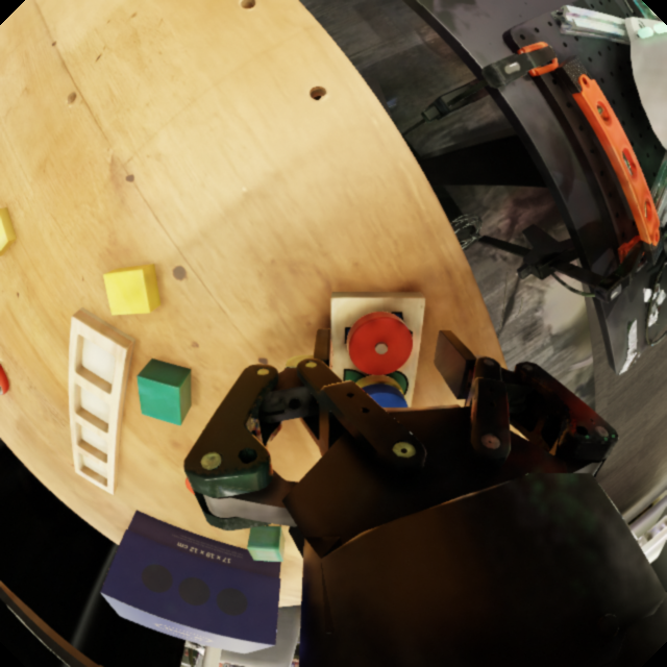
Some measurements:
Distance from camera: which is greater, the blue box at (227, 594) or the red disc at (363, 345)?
Probably the blue box.

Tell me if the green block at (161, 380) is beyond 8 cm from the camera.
Yep

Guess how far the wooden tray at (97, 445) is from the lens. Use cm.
It's roughly 23.2 cm from the lens.

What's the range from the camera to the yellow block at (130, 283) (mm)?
It's 157 mm away.

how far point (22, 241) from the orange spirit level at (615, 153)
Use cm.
~50.8 cm

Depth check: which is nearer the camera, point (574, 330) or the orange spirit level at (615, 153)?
I'd say the orange spirit level at (615, 153).

